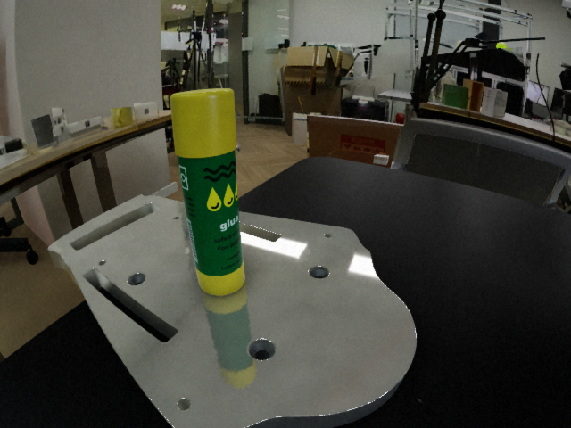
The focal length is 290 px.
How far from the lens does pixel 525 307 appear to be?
167mm

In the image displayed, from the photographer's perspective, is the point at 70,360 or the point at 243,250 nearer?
the point at 70,360

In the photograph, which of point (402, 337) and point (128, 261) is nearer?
point (402, 337)

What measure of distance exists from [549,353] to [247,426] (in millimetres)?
196

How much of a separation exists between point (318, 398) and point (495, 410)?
0.102 metres

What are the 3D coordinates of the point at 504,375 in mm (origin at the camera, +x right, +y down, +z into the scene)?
(130, 96, 122)

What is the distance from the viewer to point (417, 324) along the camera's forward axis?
0.168 meters

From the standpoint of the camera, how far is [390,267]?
0.727 ft

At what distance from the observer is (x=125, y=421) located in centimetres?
10.5

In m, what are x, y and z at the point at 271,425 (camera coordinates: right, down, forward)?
(-0.006, 0.092, 0.105)

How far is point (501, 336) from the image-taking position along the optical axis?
14.8 centimetres

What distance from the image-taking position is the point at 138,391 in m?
0.122

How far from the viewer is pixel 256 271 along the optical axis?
189mm

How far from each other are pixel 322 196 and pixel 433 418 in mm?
264

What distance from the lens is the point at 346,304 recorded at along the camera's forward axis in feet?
0.532

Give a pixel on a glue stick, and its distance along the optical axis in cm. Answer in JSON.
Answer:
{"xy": [211, 180], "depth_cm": 13.4}

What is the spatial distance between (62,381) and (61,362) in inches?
0.59

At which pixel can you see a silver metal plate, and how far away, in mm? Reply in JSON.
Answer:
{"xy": [316, 320], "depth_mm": 152}

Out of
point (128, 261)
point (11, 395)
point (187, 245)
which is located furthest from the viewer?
point (187, 245)
